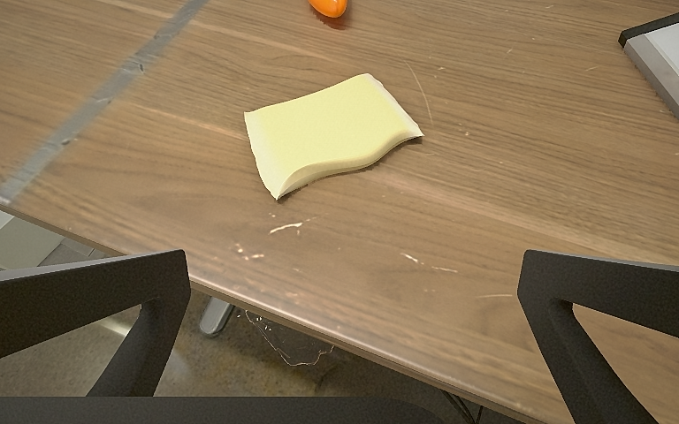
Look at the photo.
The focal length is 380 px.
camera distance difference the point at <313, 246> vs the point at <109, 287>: 17 centimeters
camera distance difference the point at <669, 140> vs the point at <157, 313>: 20 centimeters
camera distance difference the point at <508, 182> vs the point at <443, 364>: 6 centimeters
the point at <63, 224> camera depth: 25 centimeters
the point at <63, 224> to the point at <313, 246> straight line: 17 centimeters
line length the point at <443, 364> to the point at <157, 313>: 17 centimeters
